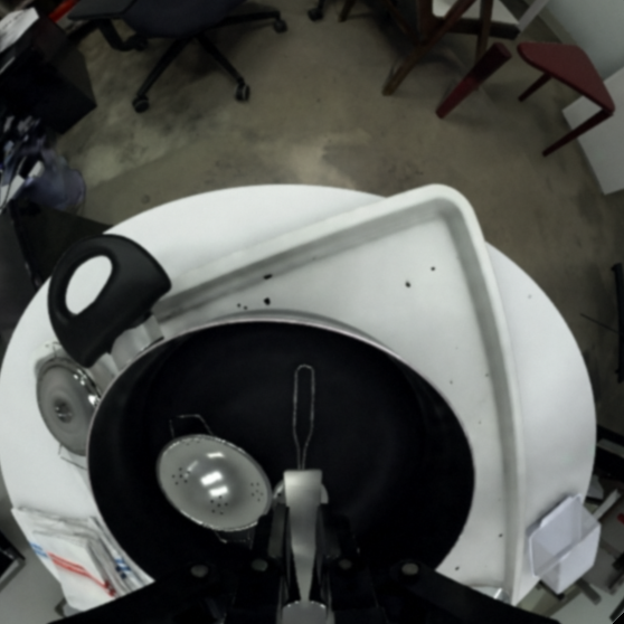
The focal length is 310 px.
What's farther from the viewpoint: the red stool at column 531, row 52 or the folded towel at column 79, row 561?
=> red stool
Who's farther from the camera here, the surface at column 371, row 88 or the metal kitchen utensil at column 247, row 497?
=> surface at column 371, row 88
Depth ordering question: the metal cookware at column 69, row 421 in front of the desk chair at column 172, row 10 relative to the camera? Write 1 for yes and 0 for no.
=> 1
